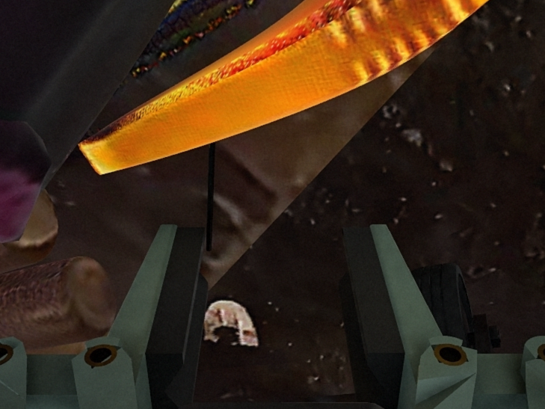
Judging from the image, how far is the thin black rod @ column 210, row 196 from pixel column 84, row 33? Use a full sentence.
distance from the thin black rod @ column 210, row 196 to pixel column 84, row 33 is roughly 91 millimeters
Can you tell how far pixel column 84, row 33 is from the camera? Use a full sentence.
Relative to the camera, pixel column 84, row 33 sits at a depth of 70 millimeters.
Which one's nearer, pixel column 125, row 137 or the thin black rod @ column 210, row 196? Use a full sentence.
Looking at pixel column 125, row 137 and the thin black rod @ column 210, row 196, what sits nearer the lens is pixel column 125, row 137.
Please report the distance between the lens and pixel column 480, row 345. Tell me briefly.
Pixel column 480, row 345 is at a depth of 545 millimeters.
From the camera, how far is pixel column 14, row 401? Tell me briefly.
The camera depth at pixel column 14, row 401 is 107 millimeters.
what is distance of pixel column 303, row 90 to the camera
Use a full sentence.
The camera sees pixel column 303, row 90 at a depth of 103 millimeters.
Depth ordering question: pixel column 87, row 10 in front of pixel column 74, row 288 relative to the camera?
yes
